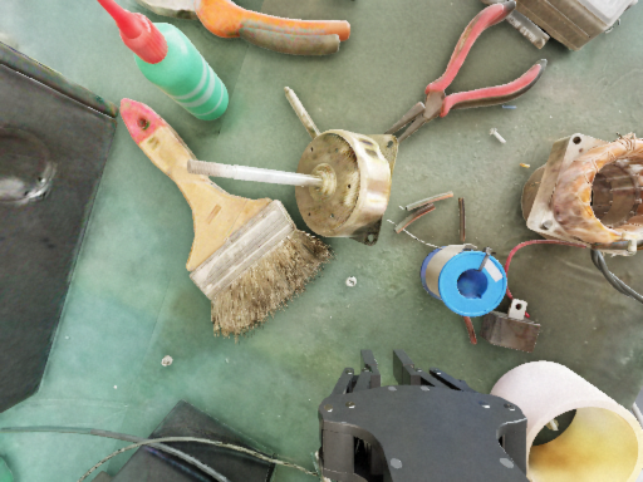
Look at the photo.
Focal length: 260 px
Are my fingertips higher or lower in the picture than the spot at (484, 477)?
Higher.
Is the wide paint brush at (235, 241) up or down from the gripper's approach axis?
Up.
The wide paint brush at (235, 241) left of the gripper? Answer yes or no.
Yes.
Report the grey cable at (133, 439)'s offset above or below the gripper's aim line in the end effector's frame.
0.066 m down.
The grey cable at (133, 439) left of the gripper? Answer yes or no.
Yes.
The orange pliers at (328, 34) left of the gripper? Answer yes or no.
Yes.
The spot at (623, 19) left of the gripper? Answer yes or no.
No.
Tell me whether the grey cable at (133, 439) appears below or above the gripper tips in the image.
Below.
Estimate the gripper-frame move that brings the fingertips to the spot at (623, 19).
0.203 m right / 0.264 m up / 0.035 m forward.
